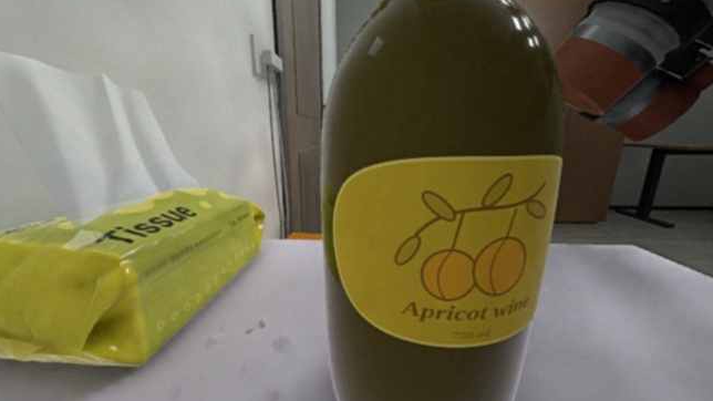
The distance from the camera to the yellow-green tissue pack at (x=127, y=270) comes out to 0.14m.
From the viewpoint of this photo, the spot at pixel (x=690, y=74) is 0.36m away.
Between the spot at pixel (x=71, y=297) and the spot at pixel (x=546, y=158), the greater distance from the camera belongs to the spot at pixel (x=71, y=297).
The olive green glass bottle at (x=440, y=59) is at a depth of 0.06m.
The vector from the yellow-green tissue pack at (x=127, y=270) to the spot at pixel (x=466, y=235) has a length of 0.17m.
The spot at pixel (x=161, y=388) lies at a distance from the olive green glass bottle at (x=440, y=59) of about 0.20m.
